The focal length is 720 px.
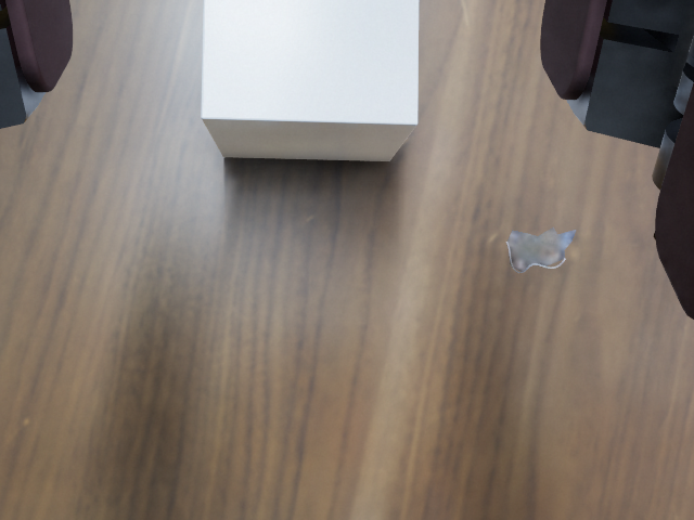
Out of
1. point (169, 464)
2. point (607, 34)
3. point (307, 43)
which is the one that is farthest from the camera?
point (169, 464)

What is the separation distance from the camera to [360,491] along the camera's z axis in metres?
0.28

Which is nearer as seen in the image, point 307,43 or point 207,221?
point 307,43

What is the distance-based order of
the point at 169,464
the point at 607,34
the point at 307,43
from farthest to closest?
1. the point at 169,464
2. the point at 307,43
3. the point at 607,34

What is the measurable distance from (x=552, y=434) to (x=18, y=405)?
207 mm

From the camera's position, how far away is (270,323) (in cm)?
28.0

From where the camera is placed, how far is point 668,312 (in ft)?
0.95

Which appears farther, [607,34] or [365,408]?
[365,408]

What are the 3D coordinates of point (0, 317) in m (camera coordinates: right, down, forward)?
(-0.131, 0.022, 0.273)

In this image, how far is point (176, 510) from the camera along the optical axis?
0.28 metres

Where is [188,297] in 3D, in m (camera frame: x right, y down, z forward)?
(-0.061, 0.014, 0.278)

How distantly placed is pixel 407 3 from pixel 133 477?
0.20 metres

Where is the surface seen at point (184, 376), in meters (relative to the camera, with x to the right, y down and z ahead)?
(-0.062, 0.045, 0.277)

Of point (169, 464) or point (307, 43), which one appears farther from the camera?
point (169, 464)

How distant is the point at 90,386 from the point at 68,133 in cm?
9.7

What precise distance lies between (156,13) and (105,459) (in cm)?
17.3

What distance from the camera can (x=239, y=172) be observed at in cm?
28.1

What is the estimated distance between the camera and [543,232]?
28.9cm

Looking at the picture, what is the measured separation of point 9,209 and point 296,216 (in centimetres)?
10.9

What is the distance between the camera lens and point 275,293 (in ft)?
0.92

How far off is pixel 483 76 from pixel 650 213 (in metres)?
0.09

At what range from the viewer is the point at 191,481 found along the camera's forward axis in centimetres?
27.6

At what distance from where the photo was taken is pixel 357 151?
263 mm
